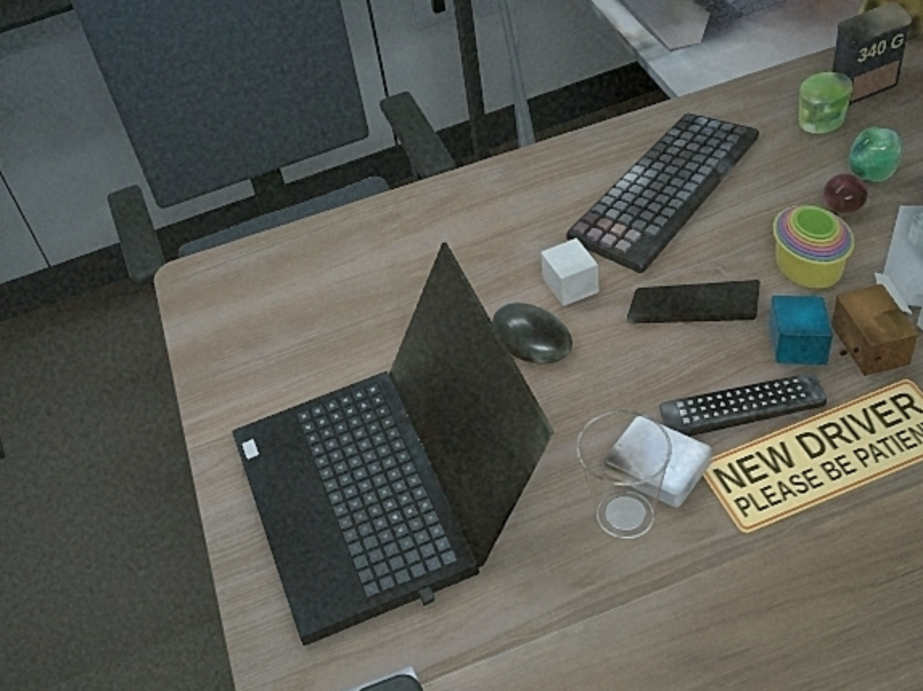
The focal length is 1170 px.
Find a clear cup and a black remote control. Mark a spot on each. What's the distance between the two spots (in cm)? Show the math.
Clear cup: at (624, 457), depth ≈ 123.5 cm
Black remote control: at (746, 405), depth ≈ 130.3 cm
Difference in the image plane ≈ 15.7 cm
Depth difference = 130.3 - 123.5 = 6.8 cm
Total distance = √(difference in the image plane² + depth difference²) = √(15.7² + 6.8²) = 17.1 cm
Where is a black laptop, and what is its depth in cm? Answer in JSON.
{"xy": [369, 507], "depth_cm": 128.5}
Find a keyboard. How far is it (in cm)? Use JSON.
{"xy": [650, 211], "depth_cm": 151.9}
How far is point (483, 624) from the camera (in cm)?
119.8
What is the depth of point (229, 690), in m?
2.124
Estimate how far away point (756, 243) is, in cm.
148.1
